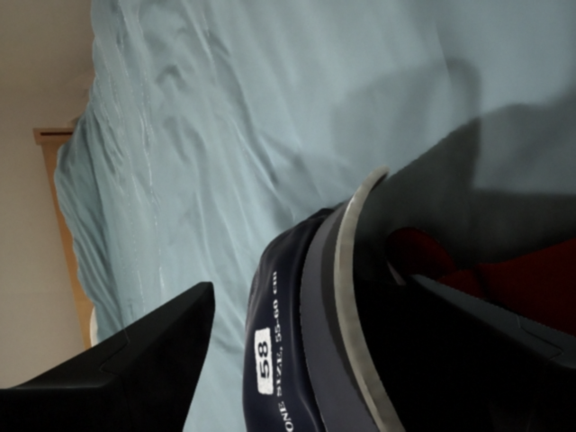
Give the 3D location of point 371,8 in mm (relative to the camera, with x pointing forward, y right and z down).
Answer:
(167, 43, -108)

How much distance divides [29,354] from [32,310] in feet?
0.632

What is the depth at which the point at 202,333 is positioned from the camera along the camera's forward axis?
91 millimetres

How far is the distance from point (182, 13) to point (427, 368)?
0.468 m

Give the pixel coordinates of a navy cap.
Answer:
[283, 387]

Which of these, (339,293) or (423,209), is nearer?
(339,293)

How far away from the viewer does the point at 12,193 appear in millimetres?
1543

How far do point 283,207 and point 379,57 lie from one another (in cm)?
17.2

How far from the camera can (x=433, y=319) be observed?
0.089 metres

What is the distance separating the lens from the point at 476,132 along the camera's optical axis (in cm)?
14.2

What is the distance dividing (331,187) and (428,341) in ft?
0.570

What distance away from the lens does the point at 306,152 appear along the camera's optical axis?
0.261 meters

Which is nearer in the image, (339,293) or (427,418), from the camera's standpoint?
(339,293)

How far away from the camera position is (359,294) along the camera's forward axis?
0.148 metres

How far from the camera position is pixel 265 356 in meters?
0.168

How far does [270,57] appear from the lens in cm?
26.7

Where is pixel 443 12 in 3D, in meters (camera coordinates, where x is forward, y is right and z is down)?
(0.138, 0.067, -0.088)

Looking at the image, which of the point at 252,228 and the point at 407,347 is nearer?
the point at 407,347
